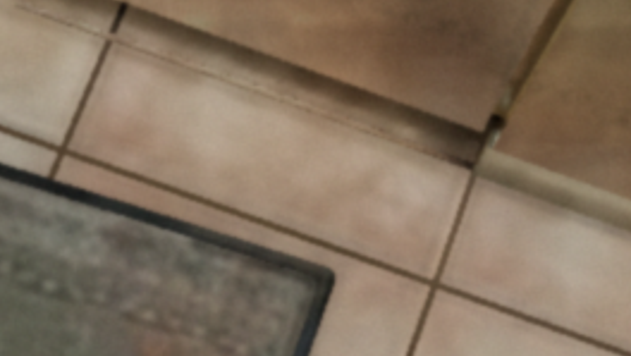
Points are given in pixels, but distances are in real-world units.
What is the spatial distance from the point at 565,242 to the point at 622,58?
433 millimetres

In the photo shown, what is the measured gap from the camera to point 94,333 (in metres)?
1.51

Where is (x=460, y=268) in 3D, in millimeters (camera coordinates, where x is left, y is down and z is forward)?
(-128, 81, 1540)

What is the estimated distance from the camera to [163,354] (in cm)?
150.8

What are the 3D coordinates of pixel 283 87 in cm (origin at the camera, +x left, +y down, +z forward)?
(2.9, -8.2, 157.0)

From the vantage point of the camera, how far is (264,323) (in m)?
1.52

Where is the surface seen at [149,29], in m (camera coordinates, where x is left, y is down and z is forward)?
(0.148, -0.133, 1.577)

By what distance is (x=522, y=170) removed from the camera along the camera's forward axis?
1.49 meters

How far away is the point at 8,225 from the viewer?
1527mm

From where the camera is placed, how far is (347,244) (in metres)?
1.54

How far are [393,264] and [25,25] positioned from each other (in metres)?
0.39

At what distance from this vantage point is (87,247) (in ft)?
5.01

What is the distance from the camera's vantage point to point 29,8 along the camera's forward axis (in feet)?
5.16

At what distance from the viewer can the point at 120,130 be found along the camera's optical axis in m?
1.56

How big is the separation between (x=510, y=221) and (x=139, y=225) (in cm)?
32.6

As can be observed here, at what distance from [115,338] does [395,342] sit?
240mm
